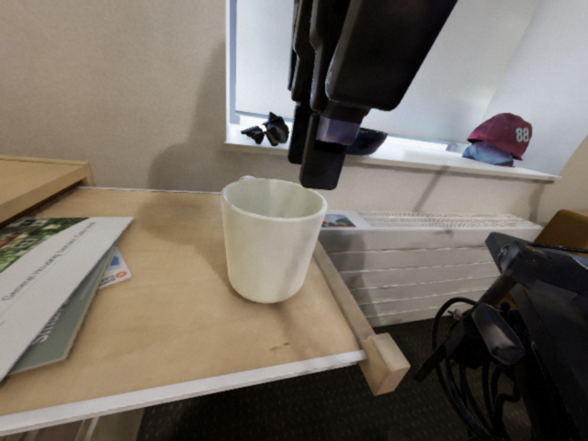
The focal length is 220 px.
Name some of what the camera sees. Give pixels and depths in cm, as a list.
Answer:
- white mug [275, 245]: 16.1 cm
- maroon cap [511, 133]: 80.5 cm
- flat grey-green rectangle [65, 325]: 15.7 cm

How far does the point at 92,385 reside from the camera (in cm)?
13.4

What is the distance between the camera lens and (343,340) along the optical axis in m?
0.185

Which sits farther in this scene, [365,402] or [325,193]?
[365,402]

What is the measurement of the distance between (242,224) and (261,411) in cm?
80.7

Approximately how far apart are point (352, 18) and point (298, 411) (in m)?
0.932

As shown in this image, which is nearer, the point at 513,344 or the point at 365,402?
the point at 513,344

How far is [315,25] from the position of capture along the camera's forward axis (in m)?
0.084

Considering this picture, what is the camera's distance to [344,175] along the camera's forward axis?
61.8cm

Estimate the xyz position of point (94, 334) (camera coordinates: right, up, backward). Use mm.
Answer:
(-149, -85, -160)

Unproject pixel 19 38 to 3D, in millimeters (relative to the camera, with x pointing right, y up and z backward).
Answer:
(-449, 299, -352)

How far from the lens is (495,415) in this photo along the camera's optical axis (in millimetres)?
242

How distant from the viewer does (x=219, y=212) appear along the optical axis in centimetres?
35.7

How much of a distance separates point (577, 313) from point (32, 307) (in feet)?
1.494

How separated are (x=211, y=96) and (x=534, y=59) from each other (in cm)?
135.1

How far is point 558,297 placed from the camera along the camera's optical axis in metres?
0.212

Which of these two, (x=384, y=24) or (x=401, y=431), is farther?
(x=401, y=431)

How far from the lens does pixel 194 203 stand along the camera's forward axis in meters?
0.373
